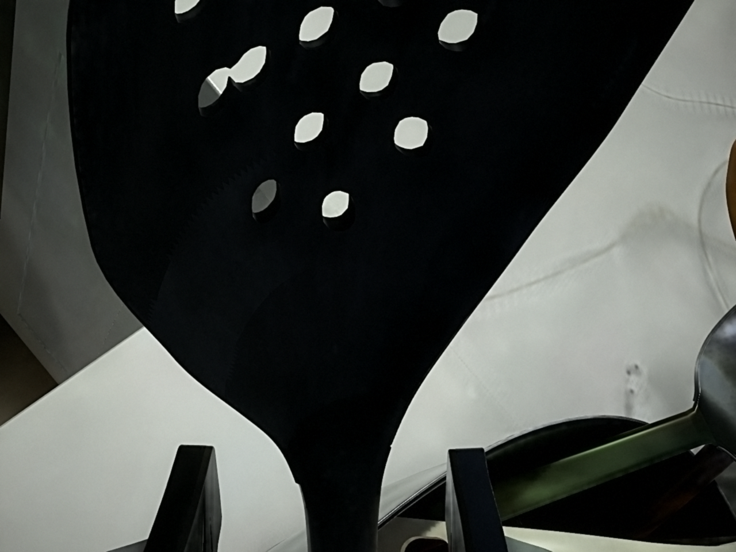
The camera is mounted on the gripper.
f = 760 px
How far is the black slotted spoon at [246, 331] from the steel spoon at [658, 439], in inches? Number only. 6.8
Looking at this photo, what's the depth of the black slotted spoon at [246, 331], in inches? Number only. 4.4
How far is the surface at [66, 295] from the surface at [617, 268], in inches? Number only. 23.8
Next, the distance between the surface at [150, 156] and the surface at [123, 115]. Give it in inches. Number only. 0.4
